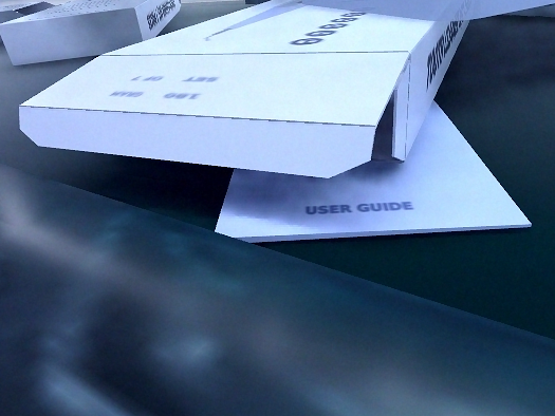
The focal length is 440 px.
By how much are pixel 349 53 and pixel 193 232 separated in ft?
0.19

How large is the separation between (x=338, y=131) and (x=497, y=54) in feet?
0.56

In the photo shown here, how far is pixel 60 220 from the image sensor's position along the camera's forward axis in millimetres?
103

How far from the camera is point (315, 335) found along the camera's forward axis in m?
0.07

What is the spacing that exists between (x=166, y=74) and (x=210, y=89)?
20mm

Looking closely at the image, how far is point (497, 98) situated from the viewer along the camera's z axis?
159mm

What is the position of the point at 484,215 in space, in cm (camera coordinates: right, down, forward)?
(4.4, 0.2, 9.3)

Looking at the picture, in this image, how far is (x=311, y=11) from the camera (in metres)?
0.18

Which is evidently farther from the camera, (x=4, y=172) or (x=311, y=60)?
(x=4, y=172)

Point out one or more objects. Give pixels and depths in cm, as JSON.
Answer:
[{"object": "white box", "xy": [217, 78], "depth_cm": 10.8}]

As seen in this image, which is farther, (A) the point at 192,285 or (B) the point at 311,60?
(B) the point at 311,60

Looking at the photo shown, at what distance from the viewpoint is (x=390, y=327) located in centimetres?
6.5

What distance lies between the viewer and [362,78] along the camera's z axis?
94 millimetres

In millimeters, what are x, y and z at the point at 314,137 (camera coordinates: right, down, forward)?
(7, -13, 84)

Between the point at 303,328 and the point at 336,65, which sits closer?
the point at 303,328

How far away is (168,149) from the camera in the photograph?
9.8 cm

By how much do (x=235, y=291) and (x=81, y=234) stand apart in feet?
0.14

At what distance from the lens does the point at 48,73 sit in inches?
11.29
